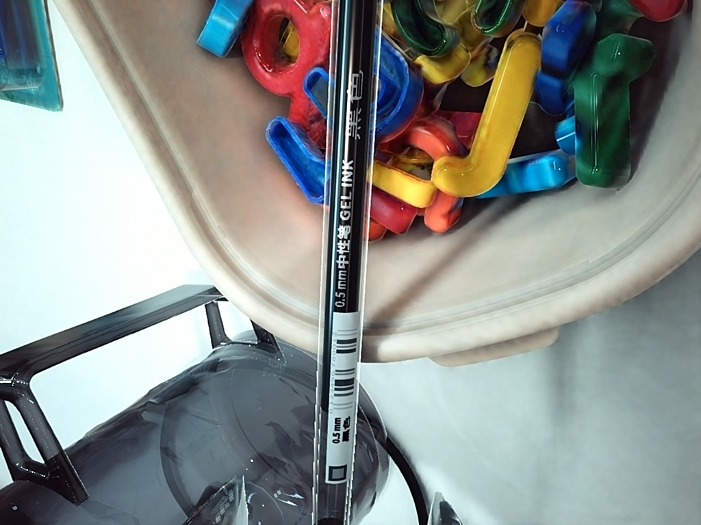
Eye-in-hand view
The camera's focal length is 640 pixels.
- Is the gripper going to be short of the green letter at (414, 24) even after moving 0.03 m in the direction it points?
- yep
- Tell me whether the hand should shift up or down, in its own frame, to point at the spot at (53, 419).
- down
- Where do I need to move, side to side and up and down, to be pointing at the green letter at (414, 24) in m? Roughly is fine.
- 0.01 m to the right, 0.07 m up
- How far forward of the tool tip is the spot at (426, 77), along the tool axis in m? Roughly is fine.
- 0.05 m
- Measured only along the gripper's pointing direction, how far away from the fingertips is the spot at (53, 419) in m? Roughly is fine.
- 0.17 m
